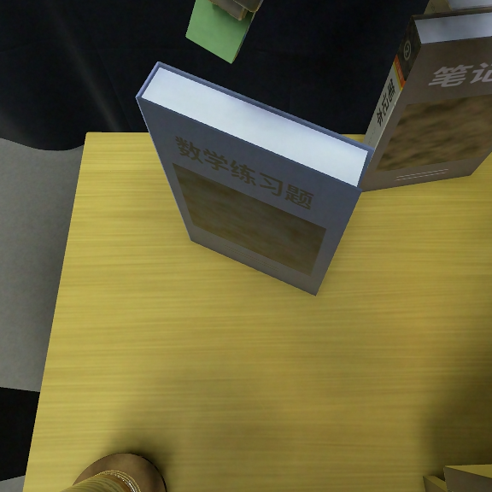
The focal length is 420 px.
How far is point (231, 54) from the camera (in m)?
0.187
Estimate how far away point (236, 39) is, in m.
0.180
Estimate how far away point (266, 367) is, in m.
0.463
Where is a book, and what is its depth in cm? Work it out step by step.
Location: (269, 186)
Edges: (153, 145), (347, 223)
Apparent size = √((347 − 153)² + (223 − 145)²) = 209 px
True size ≈ 16.6 cm
Distance = focal length × true size ÷ apparent size = 420 × 16.6 ÷ 209 = 33.4 cm
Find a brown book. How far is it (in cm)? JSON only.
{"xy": [424, 117], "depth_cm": 41.9}
